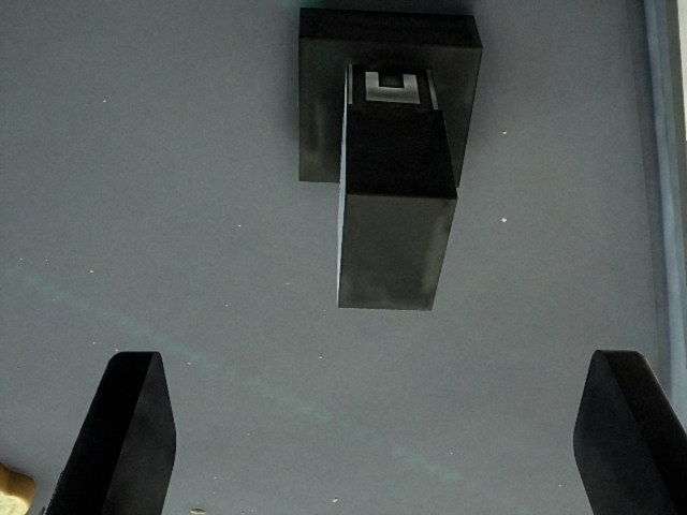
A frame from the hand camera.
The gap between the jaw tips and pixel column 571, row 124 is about 11 cm.
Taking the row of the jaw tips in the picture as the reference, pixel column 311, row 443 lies below it.
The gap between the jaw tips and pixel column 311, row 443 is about 21 cm.
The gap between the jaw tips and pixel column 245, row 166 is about 10 cm.
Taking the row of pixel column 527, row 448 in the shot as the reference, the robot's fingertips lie above it.
